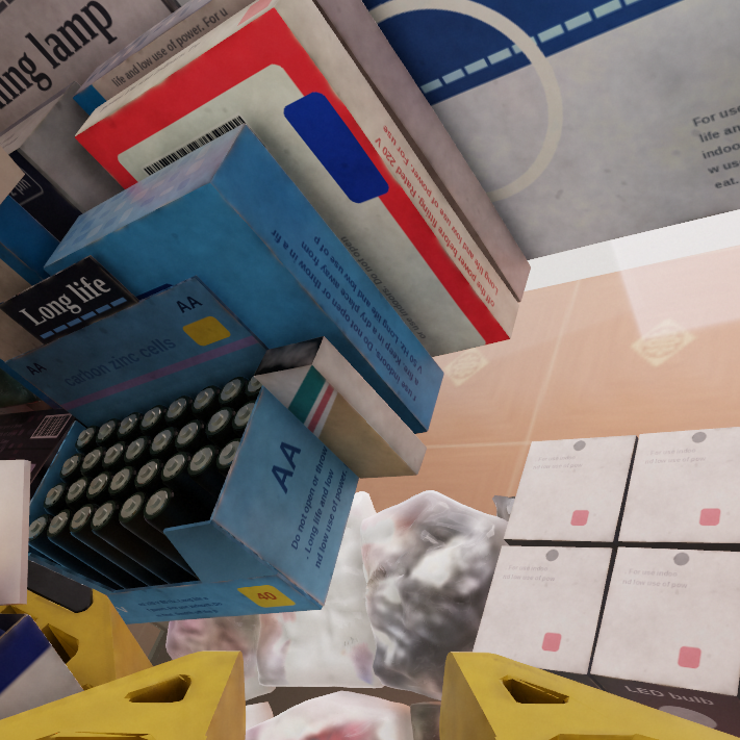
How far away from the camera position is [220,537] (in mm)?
235

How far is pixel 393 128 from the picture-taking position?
253 mm

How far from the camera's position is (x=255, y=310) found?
0.260 m

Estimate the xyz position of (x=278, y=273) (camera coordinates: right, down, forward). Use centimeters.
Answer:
(-2.8, -2.9, 24.4)

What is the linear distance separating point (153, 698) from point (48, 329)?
0.238m

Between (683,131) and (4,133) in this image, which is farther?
(4,133)

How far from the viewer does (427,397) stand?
0.950 ft

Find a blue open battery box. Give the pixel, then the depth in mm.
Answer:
[271, 526], 249 mm

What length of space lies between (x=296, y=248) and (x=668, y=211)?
128mm

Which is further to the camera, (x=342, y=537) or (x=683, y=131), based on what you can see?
(x=342, y=537)

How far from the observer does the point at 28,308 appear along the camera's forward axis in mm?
283

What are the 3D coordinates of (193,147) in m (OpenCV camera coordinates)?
(-0.058, -0.072, 0.264)

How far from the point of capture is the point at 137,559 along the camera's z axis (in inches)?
11.15

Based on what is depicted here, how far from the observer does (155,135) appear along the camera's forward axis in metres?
0.264

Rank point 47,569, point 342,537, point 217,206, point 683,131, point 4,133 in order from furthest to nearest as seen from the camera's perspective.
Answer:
point 4,133
point 342,537
point 683,131
point 217,206
point 47,569

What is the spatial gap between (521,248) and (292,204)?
0.104m

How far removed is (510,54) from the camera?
9.91 inches
